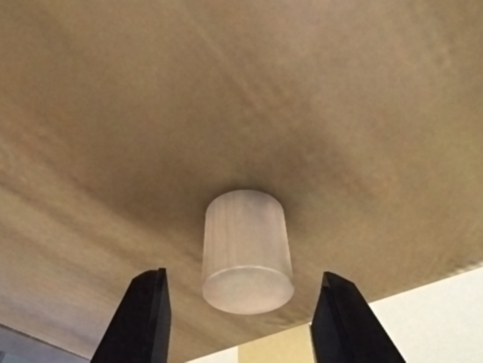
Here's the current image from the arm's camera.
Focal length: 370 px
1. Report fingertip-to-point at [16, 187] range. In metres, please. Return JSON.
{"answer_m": 0.087}
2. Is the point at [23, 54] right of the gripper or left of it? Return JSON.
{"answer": "left"}
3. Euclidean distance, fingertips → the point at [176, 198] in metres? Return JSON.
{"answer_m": 0.040}
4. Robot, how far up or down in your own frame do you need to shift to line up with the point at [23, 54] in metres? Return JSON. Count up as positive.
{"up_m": 0.073}
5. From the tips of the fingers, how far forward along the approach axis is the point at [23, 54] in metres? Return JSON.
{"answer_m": 0.017}
